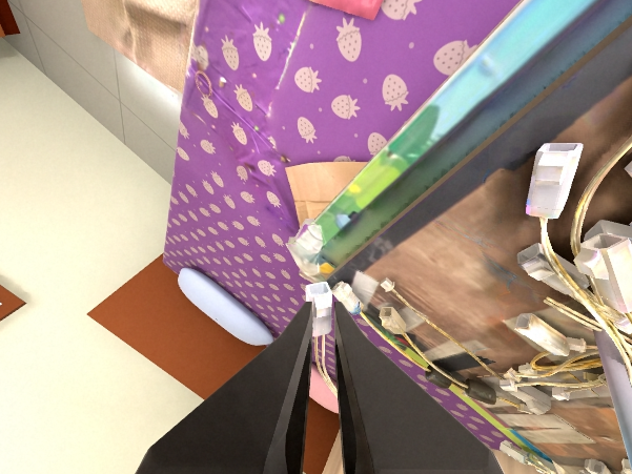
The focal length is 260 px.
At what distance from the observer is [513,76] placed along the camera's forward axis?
0.323 ft

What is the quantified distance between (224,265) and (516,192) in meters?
1.101

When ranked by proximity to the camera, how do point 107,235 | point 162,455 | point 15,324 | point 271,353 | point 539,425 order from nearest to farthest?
point 162,455, point 271,353, point 539,425, point 15,324, point 107,235

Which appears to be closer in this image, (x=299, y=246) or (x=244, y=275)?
(x=299, y=246)

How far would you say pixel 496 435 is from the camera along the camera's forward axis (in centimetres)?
88.9

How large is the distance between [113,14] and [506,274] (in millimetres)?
1607

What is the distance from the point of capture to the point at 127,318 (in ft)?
4.487

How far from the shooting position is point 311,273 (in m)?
0.265

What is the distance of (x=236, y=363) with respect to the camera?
1.539m

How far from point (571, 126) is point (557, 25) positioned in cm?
3.3

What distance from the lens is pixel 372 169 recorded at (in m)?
0.155

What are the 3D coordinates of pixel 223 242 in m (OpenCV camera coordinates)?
(-0.339, 0.021, 0.951)

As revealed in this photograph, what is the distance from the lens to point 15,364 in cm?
118.8

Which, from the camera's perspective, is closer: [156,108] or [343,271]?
[343,271]

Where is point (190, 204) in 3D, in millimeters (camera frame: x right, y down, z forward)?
(-423, -109, 883)

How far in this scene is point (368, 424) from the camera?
0.143 feet

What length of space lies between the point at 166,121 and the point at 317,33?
135.1cm
